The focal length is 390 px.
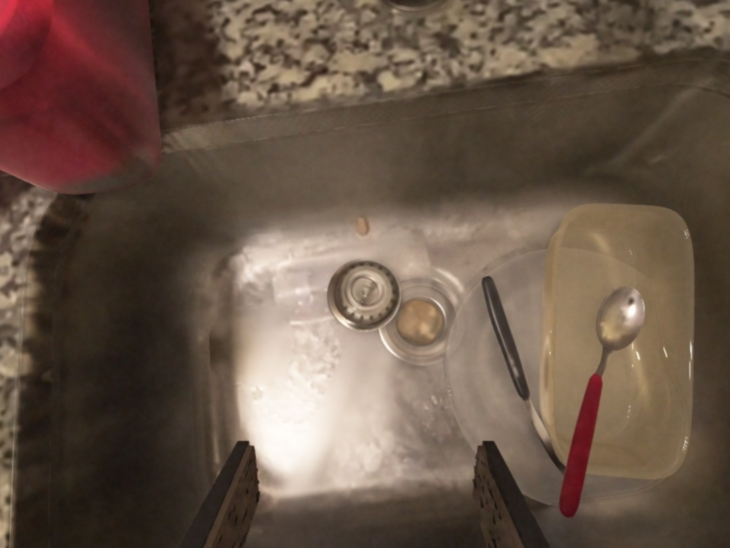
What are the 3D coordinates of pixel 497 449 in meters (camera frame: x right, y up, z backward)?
(0.046, -0.061, -0.133)

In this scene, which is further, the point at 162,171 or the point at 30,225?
the point at 162,171

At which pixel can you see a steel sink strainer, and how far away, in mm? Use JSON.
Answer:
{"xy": [353, 303], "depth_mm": 367}

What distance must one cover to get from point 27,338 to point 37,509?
8.4 cm

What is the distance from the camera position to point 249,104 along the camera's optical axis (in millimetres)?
219

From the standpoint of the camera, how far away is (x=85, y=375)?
0.771 ft

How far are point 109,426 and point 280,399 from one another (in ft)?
0.484

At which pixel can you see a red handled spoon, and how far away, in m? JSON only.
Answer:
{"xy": [620, 303], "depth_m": 0.344}

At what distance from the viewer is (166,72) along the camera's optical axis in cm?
22.5

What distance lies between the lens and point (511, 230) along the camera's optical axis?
0.391m

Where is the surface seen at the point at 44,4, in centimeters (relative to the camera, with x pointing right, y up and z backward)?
(-10.2, 8.6, -12.7)

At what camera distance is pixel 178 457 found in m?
0.309

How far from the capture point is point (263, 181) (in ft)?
0.935

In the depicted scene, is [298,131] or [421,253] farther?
[421,253]

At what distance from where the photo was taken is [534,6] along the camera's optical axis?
0.741ft

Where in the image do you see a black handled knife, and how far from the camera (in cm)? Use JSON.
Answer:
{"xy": [503, 329], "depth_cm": 33.9}

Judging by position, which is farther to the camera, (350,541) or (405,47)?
(350,541)

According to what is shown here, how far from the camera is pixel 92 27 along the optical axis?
163 mm

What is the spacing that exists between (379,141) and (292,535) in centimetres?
32.2
